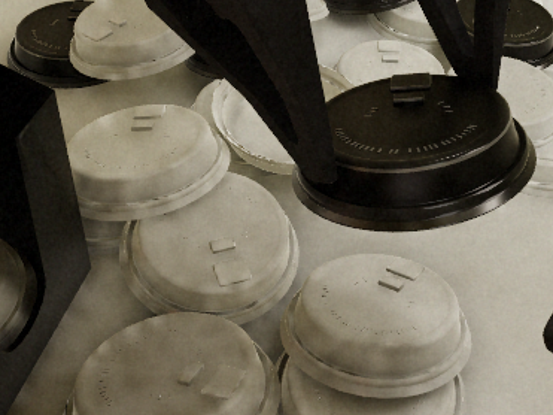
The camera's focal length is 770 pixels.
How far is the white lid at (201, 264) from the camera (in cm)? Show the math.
Real size: about 7.7 cm
Edges: (136, 297), (290, 221)
Size in the image = sqrt((290 - 136)^2 + (297 - 221)^2) = 172 px
Distance from the camera = focal length * real size / size in the image = 770 * 7.7 / 172 = 34.5 cm
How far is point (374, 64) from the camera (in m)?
0.492
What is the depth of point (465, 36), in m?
0.283
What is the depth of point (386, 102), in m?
0.272
